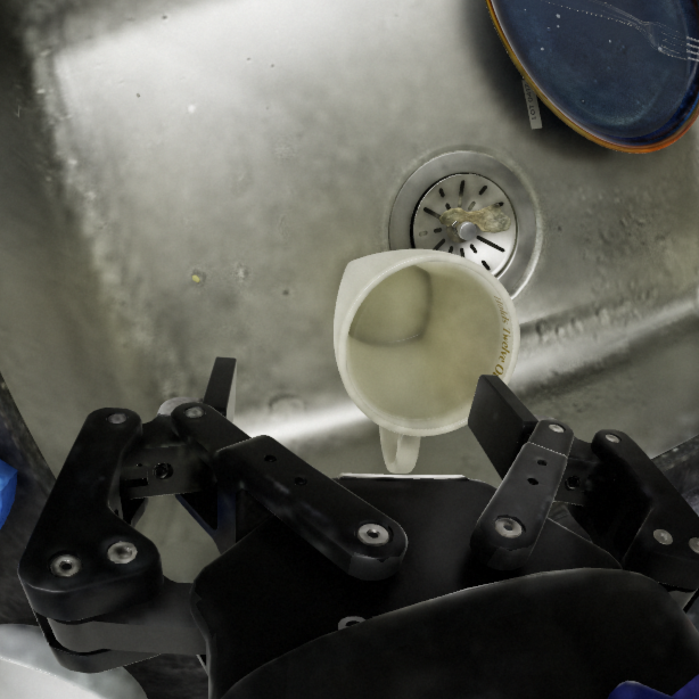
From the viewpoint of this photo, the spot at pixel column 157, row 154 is 26.4 centimeters away.
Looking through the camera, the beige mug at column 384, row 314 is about 21.9 centimeters away.
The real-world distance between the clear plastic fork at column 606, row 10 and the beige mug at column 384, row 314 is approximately 27.9 centimeters.
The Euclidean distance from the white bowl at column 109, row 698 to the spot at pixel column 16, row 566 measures 9.4 centimeters.
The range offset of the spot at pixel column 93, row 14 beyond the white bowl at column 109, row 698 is 3.5 centimeters.
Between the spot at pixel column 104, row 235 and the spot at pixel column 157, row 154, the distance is 6.5 centimeters.
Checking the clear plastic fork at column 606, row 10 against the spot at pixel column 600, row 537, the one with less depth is the spot at pixel column 600, row 537.
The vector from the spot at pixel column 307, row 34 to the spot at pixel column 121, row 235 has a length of 18.2 centimeters.
